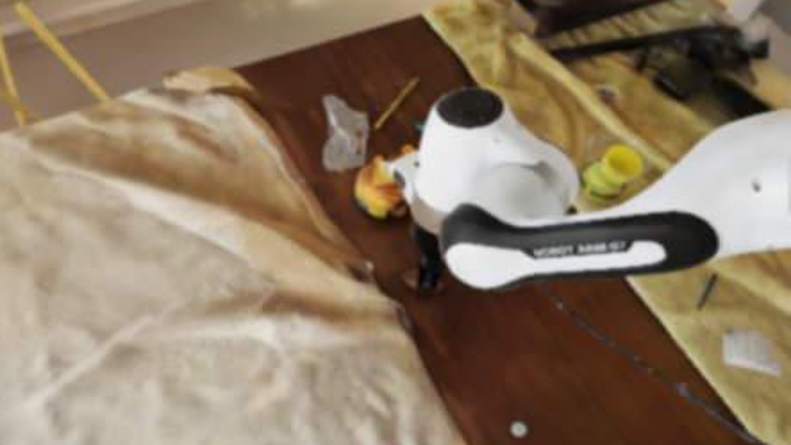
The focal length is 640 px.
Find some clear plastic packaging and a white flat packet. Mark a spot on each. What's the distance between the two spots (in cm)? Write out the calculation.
Clear plastic packaging: at (341, 156), depth: about 106.9 cm
White flat packet: at (757, 351), depth: about 92.9 cm
Gap across the image: about 67.7 cm
Depth gap = 106.9 - 92.9 = 14.0 cm
Total distance = sqrt(gap across the image^2 + depth gap^2) = sqrt(67.7^2 + 14.0^2) = 69.1 cm
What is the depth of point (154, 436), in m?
0.832
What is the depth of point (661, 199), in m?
0.519
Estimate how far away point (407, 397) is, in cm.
86.8
